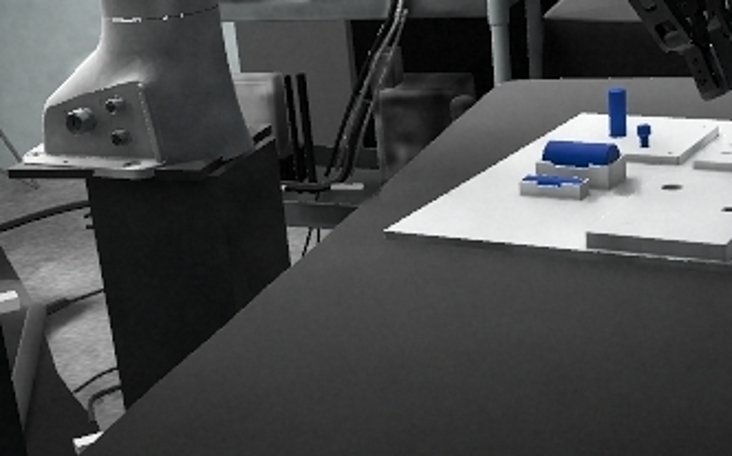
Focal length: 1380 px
The point at (223, 194) sits four feet from the camera.
The camera is separated from the point at (113, 133) by four feet.
The point at (556, 60) lies at roughly seven feet from the camera.
Judging by eye, the point at (481, 261) is three feet from the camera.
For the point at (554, 135) versus the point at (614, 69), closer to the camera is the point at (554, 135).
The point at (591, 34) has a depth from the camera of seven feet.
